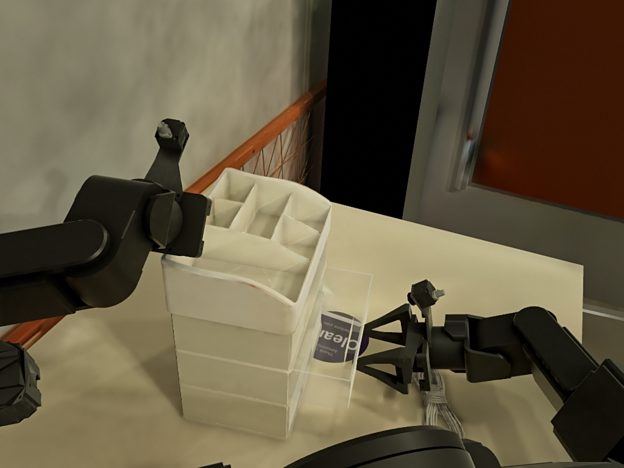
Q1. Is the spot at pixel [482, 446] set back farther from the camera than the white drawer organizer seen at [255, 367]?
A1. No

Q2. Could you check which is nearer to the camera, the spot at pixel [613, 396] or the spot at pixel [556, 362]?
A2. The spot at pixel [613, 396]

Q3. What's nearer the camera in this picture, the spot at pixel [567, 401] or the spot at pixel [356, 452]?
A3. The spot at pixel [356, 452]

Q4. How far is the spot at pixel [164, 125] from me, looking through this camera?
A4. 60.3 cm

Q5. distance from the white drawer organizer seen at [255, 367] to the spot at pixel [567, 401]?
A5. 35.0 cm

